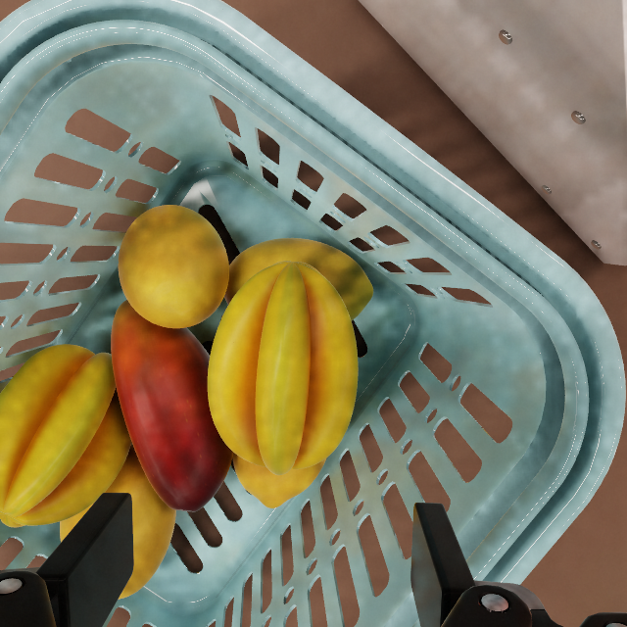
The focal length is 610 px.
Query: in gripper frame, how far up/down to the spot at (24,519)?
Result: 6.4cm down
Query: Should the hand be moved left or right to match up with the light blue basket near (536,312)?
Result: right
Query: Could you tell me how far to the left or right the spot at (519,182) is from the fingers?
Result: 12.8cm right
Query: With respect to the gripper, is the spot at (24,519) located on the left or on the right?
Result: left
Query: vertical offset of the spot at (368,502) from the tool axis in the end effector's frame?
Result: 5.7cm down
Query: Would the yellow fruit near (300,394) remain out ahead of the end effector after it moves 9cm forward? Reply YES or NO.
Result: YES
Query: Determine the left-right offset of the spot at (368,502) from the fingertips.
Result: 3.4cm right
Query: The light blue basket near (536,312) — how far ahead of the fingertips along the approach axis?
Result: 4.0cm
